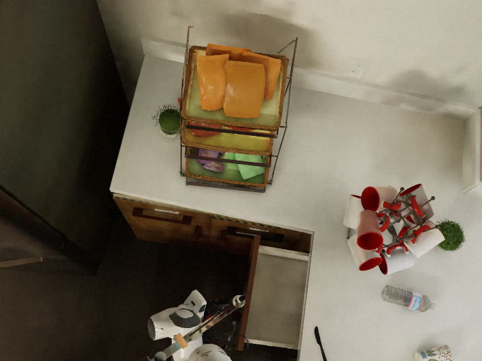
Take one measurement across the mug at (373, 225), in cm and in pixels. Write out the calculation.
Real size ≈ 12.4 cm
Edges: (373, 211), (373, 249)
Size in the image = 249 - 211 = 38 px
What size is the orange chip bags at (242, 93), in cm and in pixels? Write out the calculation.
Real size ≈ 17.2 cm
Edges: (241, 117), (245, 61)
Size in the image = sqrt((245 - 241)^2 + (117 - 61)^2) = 56 px
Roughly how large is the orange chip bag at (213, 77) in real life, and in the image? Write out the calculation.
Real size ≈ 16.4 cm
Edges: (212, 55), (215, 109)
Size in the image = sqrt((215 - 212)^2 + (109 - 55)^2) = 54 px
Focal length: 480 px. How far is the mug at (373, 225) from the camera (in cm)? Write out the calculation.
Distance = focal length * real size / size in the image = 480 * 12.4 / 38 = 156.6 cm
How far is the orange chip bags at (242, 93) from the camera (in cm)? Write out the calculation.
Distance = focal length * real size / size in the image = 480 * 17.2 / 56 = 147.4 cm
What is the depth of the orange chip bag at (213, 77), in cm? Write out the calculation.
Distance = focal length * real size / size in the image = 480 * 16.4 / 54 = 145.8 cm
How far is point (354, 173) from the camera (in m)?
1.898
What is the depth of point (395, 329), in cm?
175.0
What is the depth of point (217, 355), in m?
1.277
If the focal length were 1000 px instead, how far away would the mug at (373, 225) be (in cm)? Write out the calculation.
Distance = focal length * real size / size in the image = 1000 * 12.4 / 38 = 326.3 cm
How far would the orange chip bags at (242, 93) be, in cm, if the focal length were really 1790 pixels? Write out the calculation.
Distance = focal length * real size / size in the image = 1790 * 17.2 / 56 = 549.8 cm
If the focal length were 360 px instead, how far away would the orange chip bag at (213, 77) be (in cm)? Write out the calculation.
Distance = focal length * real size / size in the image = 360 * 16.4 / 54 = 109.3 cm
